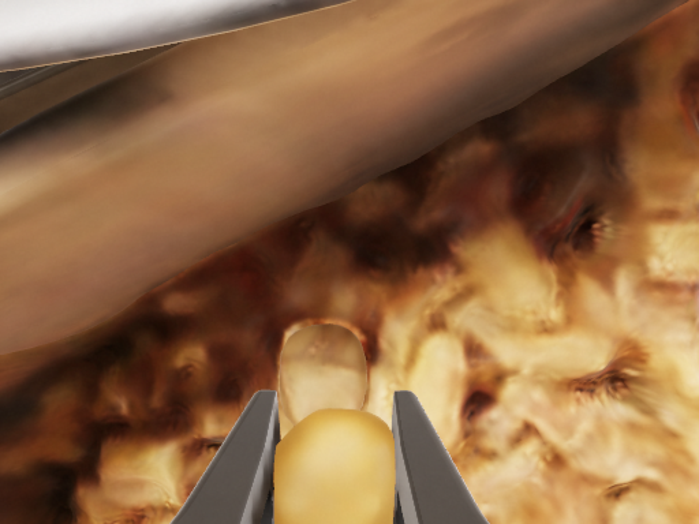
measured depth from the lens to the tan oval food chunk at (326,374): 20 cm.
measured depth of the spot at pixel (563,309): 19 cm.
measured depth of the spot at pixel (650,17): 17 cm.
